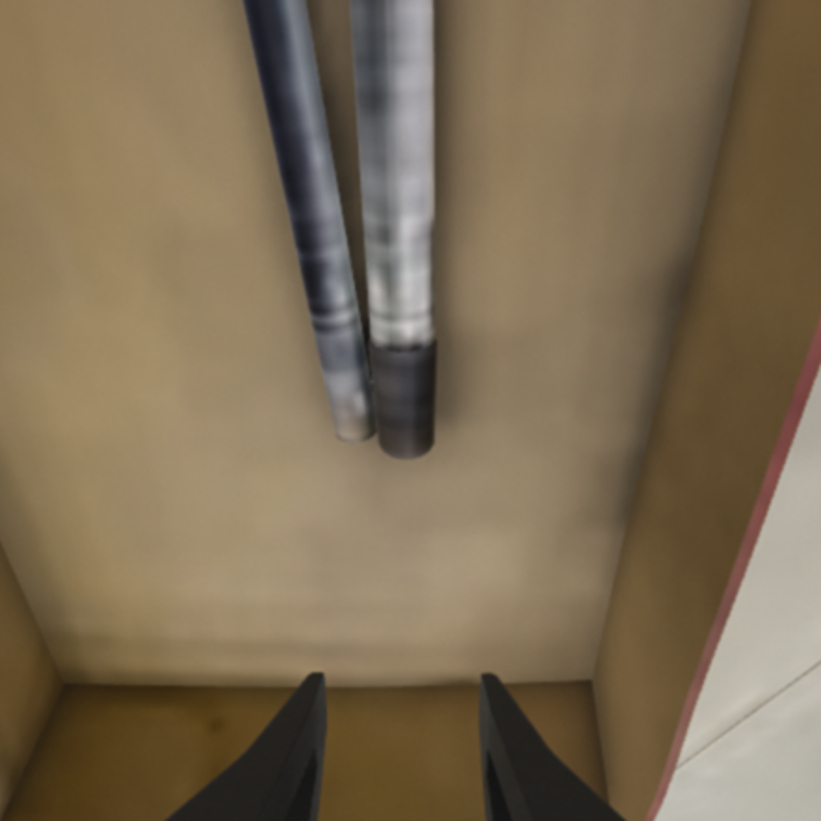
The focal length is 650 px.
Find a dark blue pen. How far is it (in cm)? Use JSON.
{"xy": [288, 116], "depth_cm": 14.3}
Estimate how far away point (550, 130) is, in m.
0.157
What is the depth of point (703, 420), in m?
0.163
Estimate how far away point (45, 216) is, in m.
0.167
